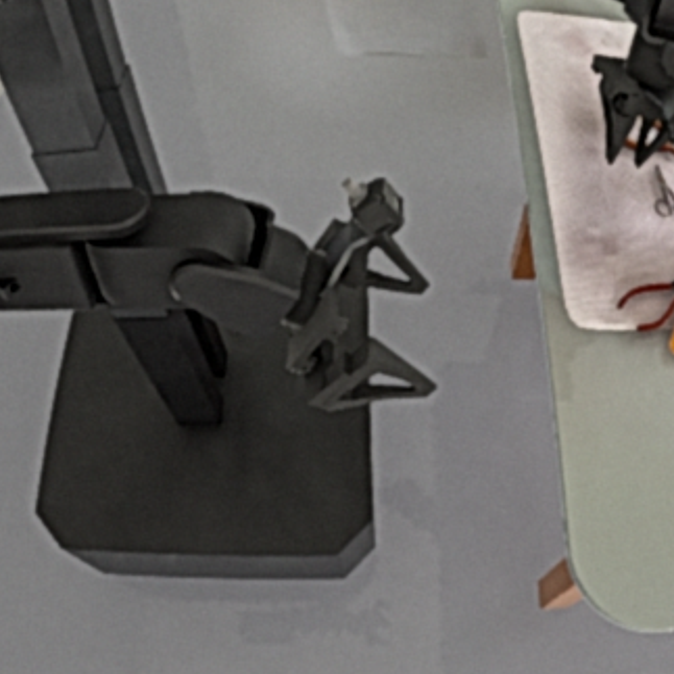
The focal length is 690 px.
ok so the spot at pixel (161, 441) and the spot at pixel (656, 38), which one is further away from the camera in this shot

the spot at pixel (161, 441)

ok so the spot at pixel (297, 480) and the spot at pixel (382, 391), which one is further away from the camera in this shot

the spot at pixel (297, 480)

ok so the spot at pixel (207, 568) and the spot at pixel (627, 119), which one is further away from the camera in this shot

the spot at pixel (207, 568)

